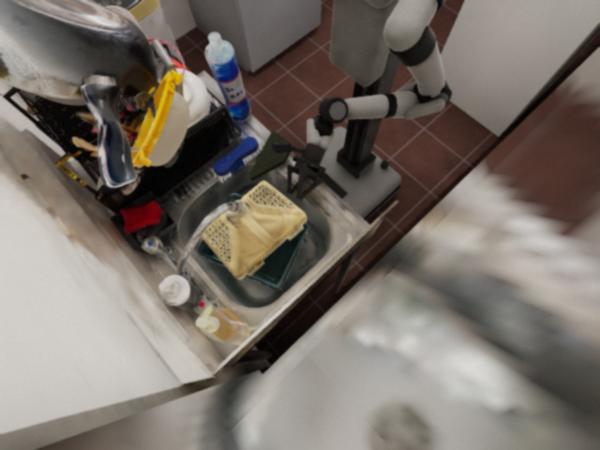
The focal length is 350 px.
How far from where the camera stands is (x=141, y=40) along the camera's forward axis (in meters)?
0.607

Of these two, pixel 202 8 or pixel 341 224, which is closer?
pixel 341 224

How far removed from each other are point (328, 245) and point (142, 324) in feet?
1.939

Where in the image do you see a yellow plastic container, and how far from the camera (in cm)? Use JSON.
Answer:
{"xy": [258, 217], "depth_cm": 95.9}

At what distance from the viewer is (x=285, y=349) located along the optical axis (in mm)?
1695

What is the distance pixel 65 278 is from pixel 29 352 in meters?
0.195

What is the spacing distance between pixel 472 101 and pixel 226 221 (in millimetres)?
1797

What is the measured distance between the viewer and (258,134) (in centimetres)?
109.1

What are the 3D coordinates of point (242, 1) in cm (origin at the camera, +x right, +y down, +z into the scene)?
(-29.5, -114.4, 178.5)

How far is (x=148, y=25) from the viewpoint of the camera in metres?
1.404

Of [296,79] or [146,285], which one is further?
[296,79]

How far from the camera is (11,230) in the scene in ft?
1.469

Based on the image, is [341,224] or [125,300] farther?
[341,224]

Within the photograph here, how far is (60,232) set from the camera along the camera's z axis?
593 mm

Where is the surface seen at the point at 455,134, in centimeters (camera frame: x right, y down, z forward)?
(93.3, -54.4, 209.8)

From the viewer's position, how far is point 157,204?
36.88 inches

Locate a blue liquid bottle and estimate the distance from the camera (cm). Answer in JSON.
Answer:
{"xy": [222, 64], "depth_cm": 87.2}

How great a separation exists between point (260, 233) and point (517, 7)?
5.219ft

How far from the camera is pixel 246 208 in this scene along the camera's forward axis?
3.151 feet
